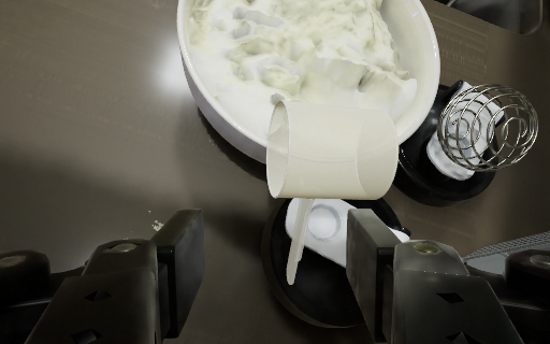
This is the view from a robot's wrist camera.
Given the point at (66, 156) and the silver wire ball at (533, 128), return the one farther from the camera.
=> The point at (66, 156) is the more distant one.
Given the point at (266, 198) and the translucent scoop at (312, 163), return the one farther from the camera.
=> The point at (266, 198) is the more distant one.
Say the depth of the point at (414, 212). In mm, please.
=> I'd estimate 291 millimetres.
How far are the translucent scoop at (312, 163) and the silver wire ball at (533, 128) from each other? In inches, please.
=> Around 5.4 inches.
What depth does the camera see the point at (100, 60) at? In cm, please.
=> Somewhere near 27.1 centimetres.
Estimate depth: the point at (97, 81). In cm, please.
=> 26.6 centimetres.
